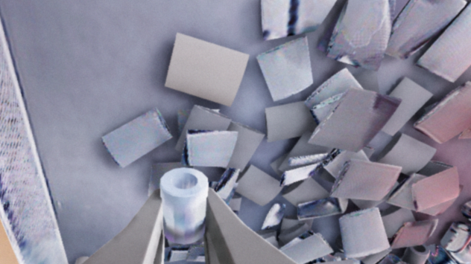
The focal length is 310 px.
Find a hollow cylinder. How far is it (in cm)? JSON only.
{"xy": [185, 187], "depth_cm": 10.8}
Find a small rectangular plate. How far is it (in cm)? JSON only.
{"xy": [308, 210], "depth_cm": 18.5}
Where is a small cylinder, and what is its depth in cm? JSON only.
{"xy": [461, 232], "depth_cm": 20.0}
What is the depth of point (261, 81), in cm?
14.8
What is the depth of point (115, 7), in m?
0.128
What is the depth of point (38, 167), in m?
0.170
